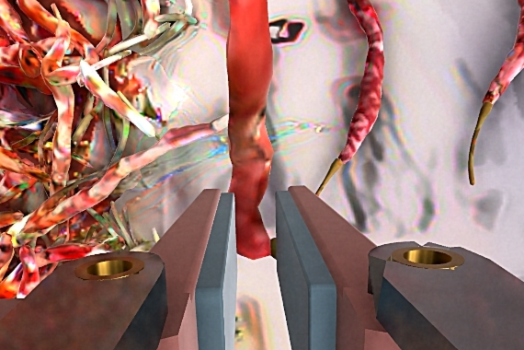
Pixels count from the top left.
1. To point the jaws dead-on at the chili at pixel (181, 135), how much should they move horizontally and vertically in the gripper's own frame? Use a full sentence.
Lining up the fingers on the chili at pixel (181, 135) means moving them 31 millimeters left and 15 millimeters up.
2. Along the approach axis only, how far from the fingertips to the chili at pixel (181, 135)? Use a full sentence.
The approach depth from the fingertips to the chili at pixel (181, 135) is about 109 millimeters.
